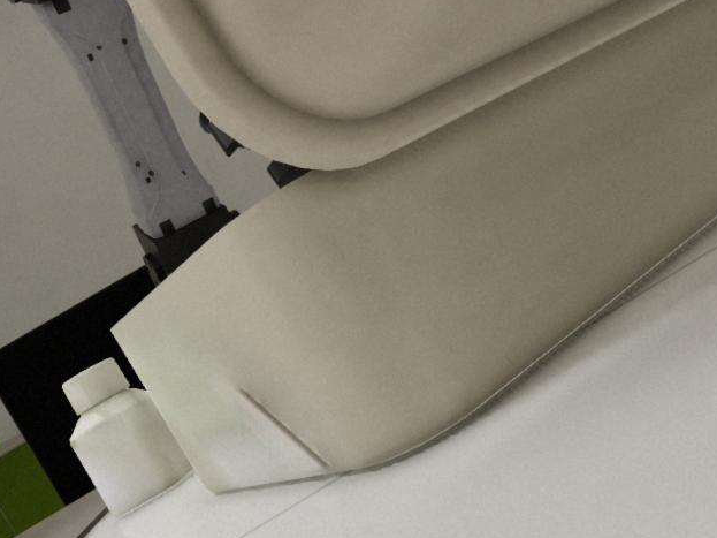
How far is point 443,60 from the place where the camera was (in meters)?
0.216

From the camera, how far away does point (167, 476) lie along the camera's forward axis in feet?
1.442

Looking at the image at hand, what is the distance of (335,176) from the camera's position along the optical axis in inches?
9.08

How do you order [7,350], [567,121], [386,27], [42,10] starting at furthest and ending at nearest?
1. [7,350]
2. [42,10]
3. [567,121]
4. [386,27]

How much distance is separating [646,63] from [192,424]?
0.207m

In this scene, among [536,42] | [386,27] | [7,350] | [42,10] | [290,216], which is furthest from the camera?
[7,350]

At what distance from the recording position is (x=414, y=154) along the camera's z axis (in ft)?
0.800

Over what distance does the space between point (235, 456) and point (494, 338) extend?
115 millimetres

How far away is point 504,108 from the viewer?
26.5 cm

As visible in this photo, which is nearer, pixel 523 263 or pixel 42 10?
pixel 523 263

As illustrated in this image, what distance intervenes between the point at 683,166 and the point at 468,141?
0.091 m

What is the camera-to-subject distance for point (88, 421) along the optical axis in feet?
1.458

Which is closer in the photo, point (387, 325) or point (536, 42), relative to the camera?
point (387, 325)

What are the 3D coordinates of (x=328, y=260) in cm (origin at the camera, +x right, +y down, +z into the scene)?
(-0.8, -0.2, 23.0)

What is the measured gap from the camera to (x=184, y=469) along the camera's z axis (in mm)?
454

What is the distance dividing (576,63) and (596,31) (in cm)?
2.0

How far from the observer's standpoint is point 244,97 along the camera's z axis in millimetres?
201

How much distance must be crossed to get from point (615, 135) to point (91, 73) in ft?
1.531

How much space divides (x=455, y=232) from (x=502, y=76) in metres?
0.044

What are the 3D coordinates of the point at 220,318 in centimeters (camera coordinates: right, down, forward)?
(-4.2, 1.5, 26.6)

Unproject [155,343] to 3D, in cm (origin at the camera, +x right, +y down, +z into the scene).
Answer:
(-7.3, 2.7, 31.8)

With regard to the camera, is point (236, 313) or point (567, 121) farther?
point (567, 121)

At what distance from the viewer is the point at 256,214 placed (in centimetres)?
23.2
